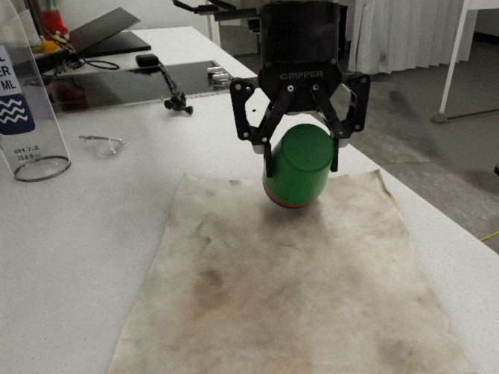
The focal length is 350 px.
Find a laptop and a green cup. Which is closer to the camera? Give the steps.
Laptop: at (111, 39), depth ≈ 129.4 cm
Green cup: at (308, 160), depth ≈ 34.0 cm
Compare the depths: 34.0 < 129.4
Closer to the camera: green cup
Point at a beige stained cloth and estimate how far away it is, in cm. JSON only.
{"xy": [203, 328], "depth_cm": 30.1}
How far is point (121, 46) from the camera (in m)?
1.20
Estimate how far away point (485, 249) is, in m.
0.39
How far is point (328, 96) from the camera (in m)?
0.35
